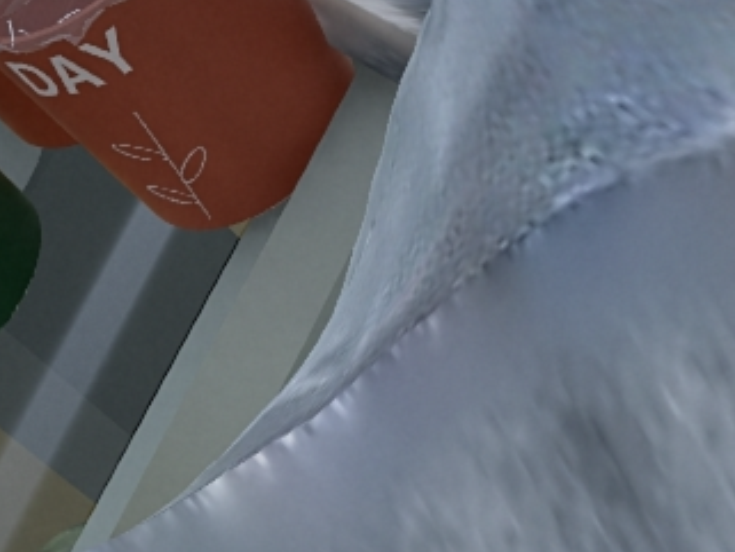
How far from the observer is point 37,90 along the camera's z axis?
1.727 feet

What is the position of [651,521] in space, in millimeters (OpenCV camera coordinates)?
(39, 34, 279)

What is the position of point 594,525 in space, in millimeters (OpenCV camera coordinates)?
(32, 35, 285)

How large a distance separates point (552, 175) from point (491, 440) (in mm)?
47

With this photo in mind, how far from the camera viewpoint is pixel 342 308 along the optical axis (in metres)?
0.38

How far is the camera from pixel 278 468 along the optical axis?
12.96 inches

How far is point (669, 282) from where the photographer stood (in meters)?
0.29

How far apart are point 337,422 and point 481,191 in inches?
1.88

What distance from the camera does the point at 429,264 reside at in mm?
340

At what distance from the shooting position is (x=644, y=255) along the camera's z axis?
11.61 inches

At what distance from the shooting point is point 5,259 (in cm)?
58.7

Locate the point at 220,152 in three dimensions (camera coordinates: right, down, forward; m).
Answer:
(-0.039, -0.033, 0.541)

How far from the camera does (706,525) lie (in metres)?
0.27

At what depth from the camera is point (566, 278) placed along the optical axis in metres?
0.30
